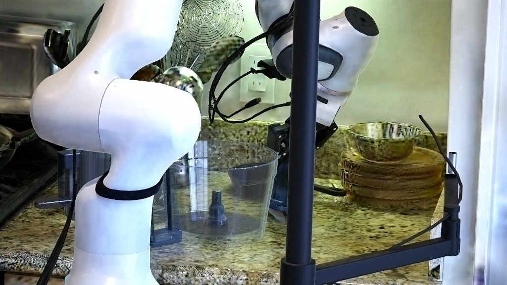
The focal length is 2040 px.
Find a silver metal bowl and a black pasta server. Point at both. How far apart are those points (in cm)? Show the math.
Silver metal bowl: at (388, 147), depth ≈ 368.5 cm
Black pasta server: at (56, 51), depth ≈ 374.4 cm
Gap in the image plane ≈ 62.8 cm
Depth gap = 374.4 - 368.5 = 5.9 cm
Distance = sqrt(gap in the image plane^2 + depth gap^2) = sqrt(62.8^2 + 5.9^2) = 63.1 cm
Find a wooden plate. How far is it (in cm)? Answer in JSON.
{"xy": [398, 192], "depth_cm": 368.2}
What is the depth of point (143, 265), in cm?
296.2
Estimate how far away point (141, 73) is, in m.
3.741
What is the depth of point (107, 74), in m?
2.931
